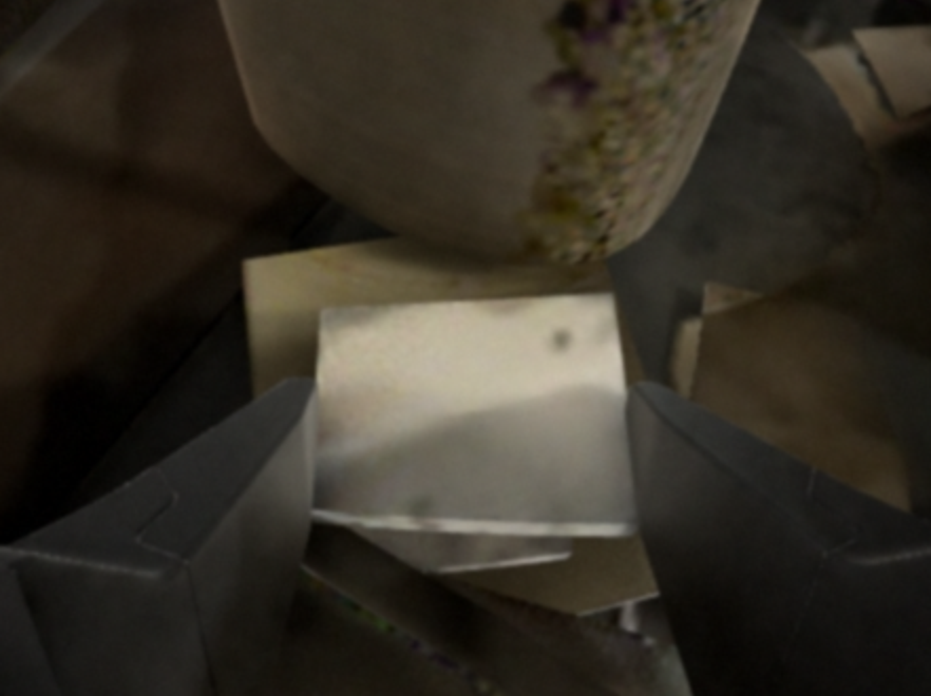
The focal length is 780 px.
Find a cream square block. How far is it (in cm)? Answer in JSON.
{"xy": [452, 458], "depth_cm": 10.5}
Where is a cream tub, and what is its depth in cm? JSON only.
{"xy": [509, 121], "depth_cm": 11.4}
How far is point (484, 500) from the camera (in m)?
0.101
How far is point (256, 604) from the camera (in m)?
0.076
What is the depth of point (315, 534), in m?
0.114
